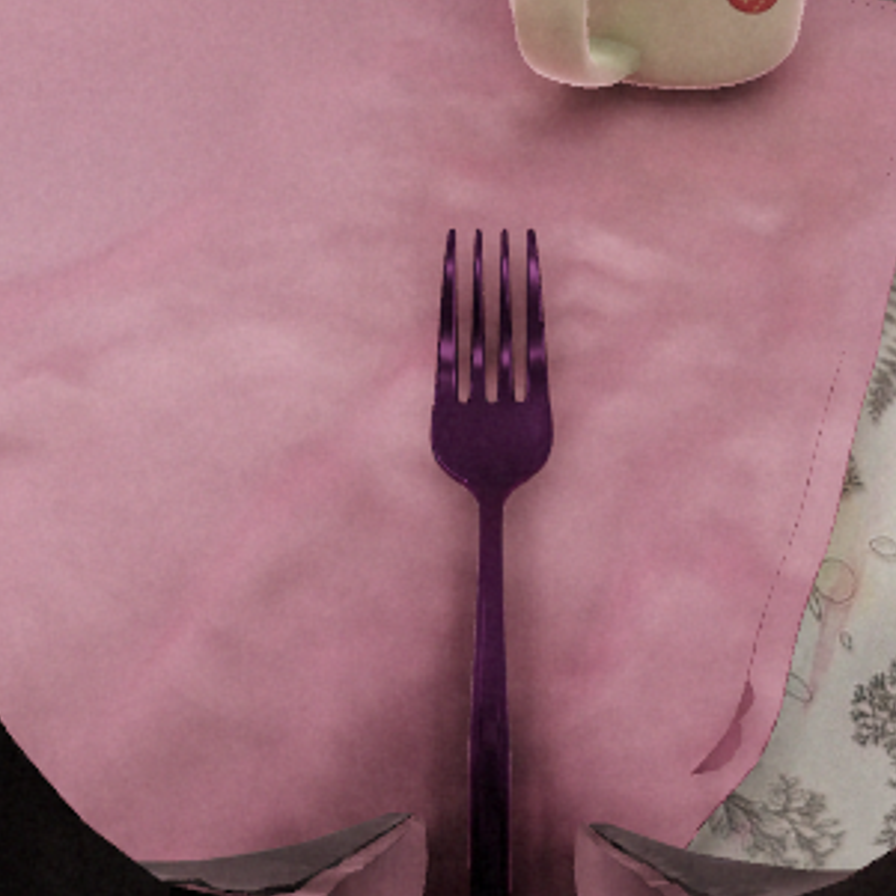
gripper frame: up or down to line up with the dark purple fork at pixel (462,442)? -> Up.
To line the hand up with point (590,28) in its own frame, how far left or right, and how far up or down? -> Right by 1.0 in, then up by 5.1 in.
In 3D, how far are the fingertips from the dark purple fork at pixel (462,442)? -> 2.8 in.
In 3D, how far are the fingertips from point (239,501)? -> 3.0 in.
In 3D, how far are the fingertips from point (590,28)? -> 7.5 in.
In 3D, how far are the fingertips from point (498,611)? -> 1.3 in.
